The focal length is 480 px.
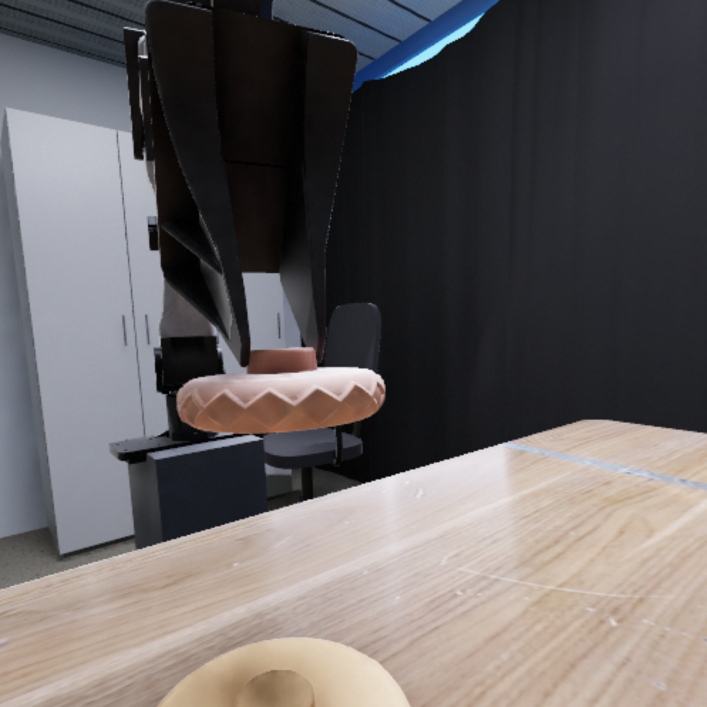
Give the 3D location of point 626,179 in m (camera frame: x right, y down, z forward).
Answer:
(0.942, -0.588, 1.704)

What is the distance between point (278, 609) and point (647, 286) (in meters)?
1.800

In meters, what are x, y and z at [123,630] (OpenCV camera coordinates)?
(-0.114, 0.138, 0.224)

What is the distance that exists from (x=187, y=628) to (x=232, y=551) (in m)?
0.081

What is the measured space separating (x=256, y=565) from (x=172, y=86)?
251mm

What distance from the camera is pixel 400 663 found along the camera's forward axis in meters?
0.196

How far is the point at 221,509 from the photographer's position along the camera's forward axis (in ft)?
1.951

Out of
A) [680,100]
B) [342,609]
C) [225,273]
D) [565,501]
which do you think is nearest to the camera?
[225,273]

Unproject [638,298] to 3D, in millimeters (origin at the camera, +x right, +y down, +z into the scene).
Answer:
(988, -183, 1681)

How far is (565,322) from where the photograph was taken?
1890 millimetres

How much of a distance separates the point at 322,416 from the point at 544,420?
2.016m

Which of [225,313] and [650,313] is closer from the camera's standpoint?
[225,313]

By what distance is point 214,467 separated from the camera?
0.588 meters

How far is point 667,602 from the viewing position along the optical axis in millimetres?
235

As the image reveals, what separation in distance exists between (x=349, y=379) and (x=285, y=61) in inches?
5.16

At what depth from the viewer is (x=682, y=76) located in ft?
5.159

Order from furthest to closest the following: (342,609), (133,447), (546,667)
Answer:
(133,447), (342,609), (546,667)

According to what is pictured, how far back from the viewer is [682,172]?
1576 mm

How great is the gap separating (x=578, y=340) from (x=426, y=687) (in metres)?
1.863

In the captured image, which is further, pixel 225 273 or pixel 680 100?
pixel 680 100

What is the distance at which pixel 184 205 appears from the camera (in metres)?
0.207

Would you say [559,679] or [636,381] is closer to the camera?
[559,679]

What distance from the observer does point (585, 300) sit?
181.1 centimetres
